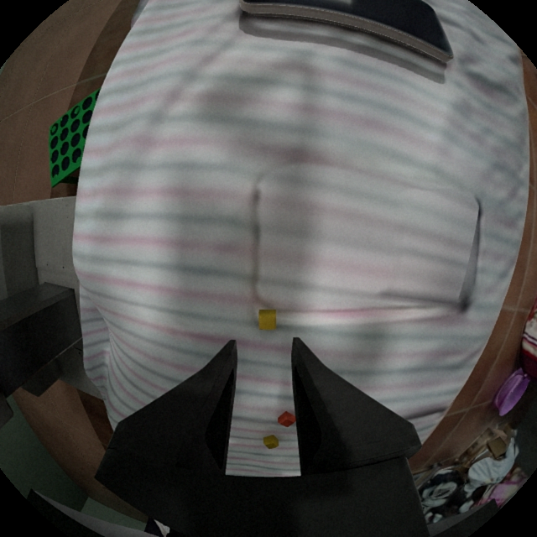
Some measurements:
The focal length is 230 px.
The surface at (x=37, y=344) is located 17.4 in from the end effector's fingertips.
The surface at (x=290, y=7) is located 8.1 in from the end effector's fingertips.
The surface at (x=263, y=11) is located 8.1 in from the end effector's fingertips.
